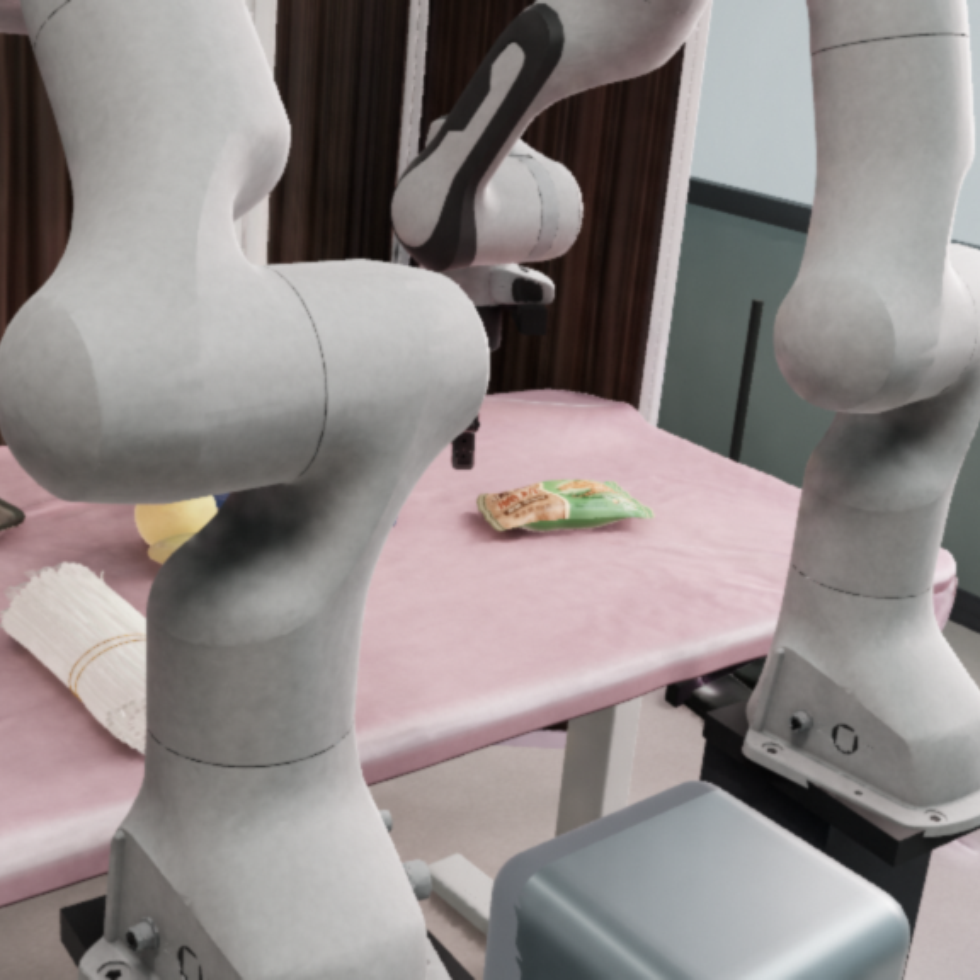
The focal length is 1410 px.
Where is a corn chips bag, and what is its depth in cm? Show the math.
Pixel: (523, 511)
Endpoints: (476, 505), (643, 505)
Apparent size = 643 - 476 = 167 px
Physical size: about 18.7 cm
Depth = focal length * physical size / apparent size = 1410 * 18.7 / 167 = 157.9 cm
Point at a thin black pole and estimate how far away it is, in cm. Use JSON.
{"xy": [739, 410], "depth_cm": 292.6}
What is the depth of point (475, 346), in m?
0.74
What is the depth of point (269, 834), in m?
0.72
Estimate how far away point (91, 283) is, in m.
0.62
